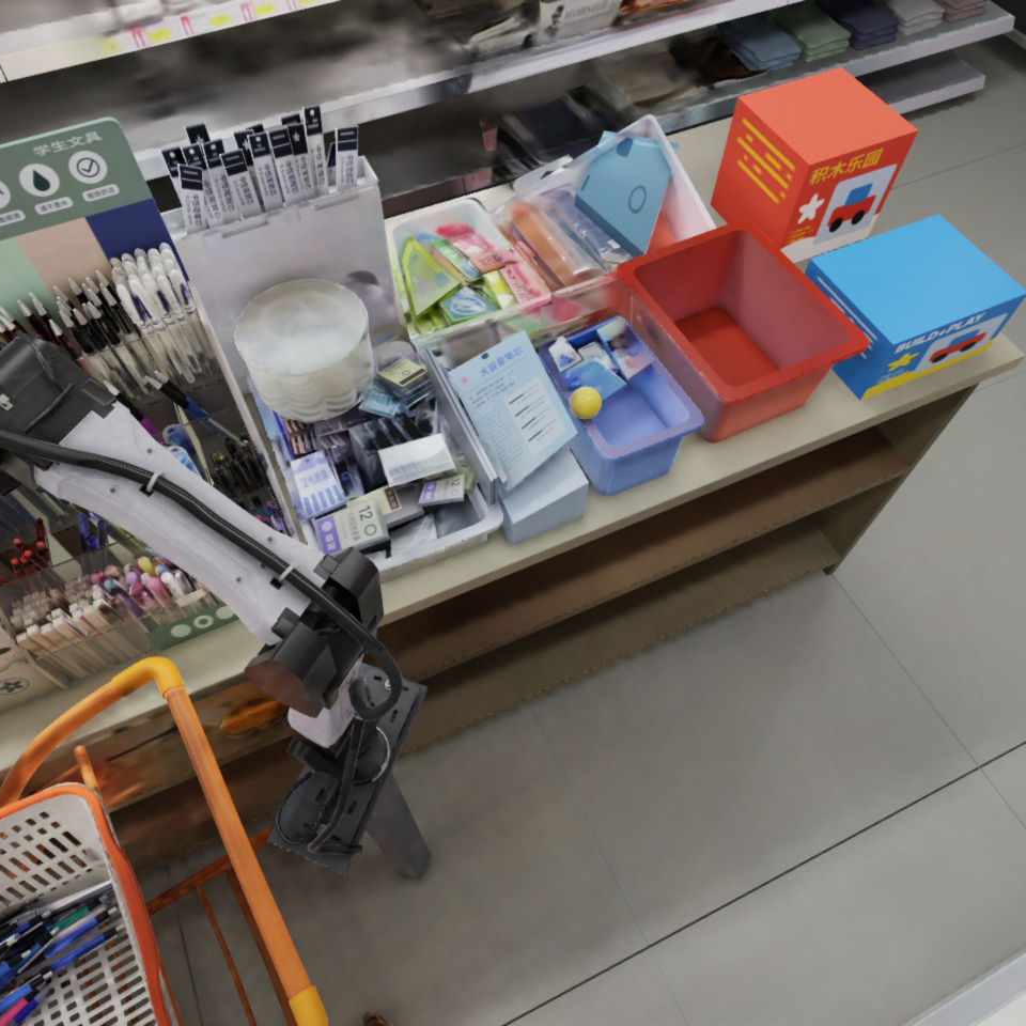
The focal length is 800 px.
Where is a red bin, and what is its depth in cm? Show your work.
Location: (692, 304)
Opposite edges: (690, 238), (797, 408)
Size in pixels = sqrt((797 - 690)^2 + (408 - 238)^2) = 201 px
Physical size ≈ 29.5 cm
Distance from the camera = focal length * physical size / size in pixels = 800 * 29.5 / 201 = 117.4 cm
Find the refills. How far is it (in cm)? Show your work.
Location: (207, 190)
Opposite edges: (173, 184), (357, 131)
Size in pixels = sqrt((357 - 173)^2 + (184 - 131)^2) = 191 px
Physical size ≈ 22.5 cm
Distance from the camera = focal length * physical size / size in pixels = 800 * 22.5 / 191 = 94.2 cm
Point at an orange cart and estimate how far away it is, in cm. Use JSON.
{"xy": [266, 928], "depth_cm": 75.1}
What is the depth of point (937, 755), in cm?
169.7
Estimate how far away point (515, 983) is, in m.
1.484
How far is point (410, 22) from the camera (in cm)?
216.1
